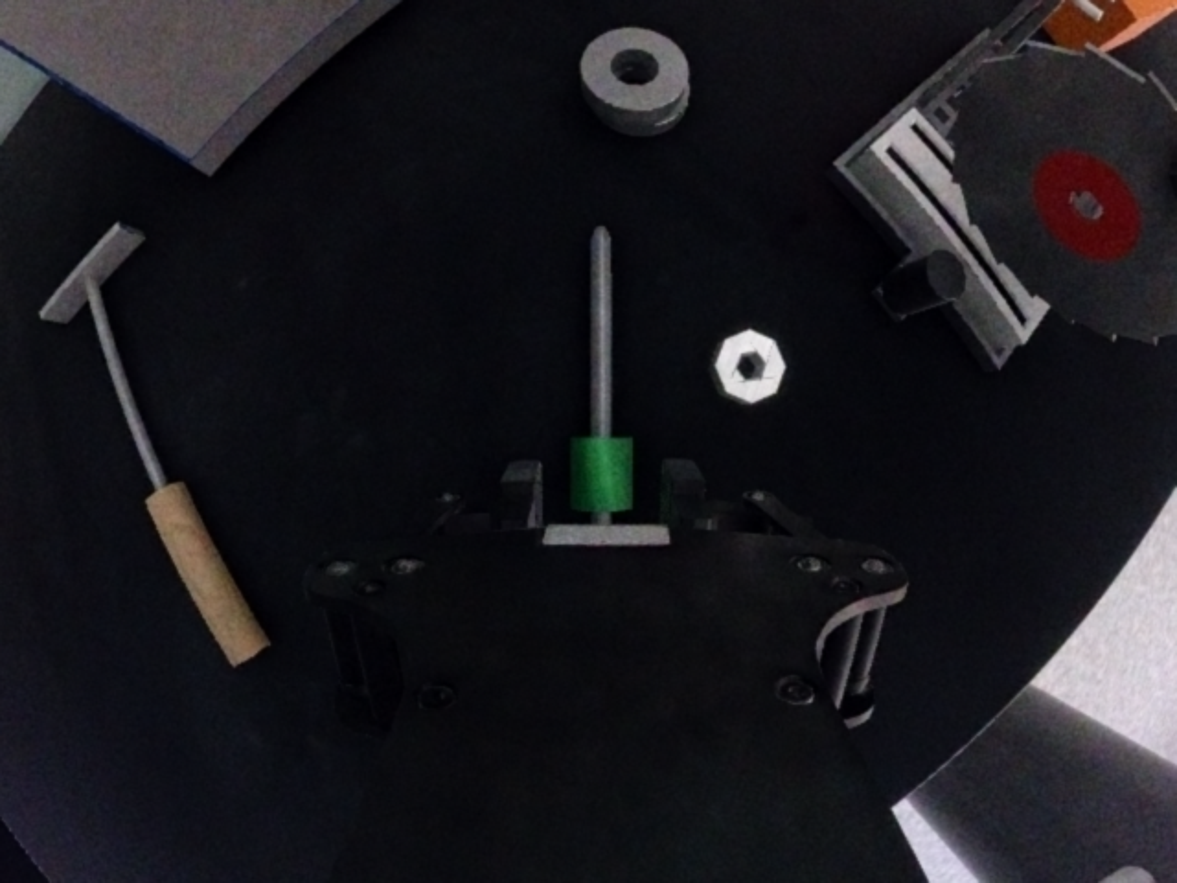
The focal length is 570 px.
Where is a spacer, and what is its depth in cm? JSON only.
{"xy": [762, 357], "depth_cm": 17.5}
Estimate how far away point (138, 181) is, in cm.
18.4
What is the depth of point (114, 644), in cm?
19.2
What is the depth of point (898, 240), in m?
0.176
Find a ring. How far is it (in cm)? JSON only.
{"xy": [659, 102], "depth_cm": 15.9}
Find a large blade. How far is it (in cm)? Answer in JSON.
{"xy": [1032, 162], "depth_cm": 10.6}
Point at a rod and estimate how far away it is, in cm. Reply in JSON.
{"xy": [604, 460], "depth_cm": 16.8}
